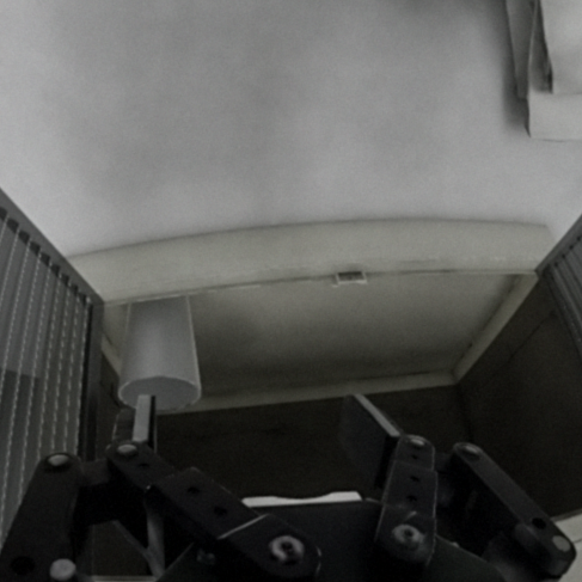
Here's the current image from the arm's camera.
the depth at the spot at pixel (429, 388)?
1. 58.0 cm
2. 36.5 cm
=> 1
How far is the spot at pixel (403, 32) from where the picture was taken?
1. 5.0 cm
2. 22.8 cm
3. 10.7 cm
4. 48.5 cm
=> 2
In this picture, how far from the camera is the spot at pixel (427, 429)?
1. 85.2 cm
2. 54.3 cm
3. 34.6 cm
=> 2
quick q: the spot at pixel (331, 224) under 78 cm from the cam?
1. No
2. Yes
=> 2
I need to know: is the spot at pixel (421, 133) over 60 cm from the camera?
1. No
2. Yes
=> 1
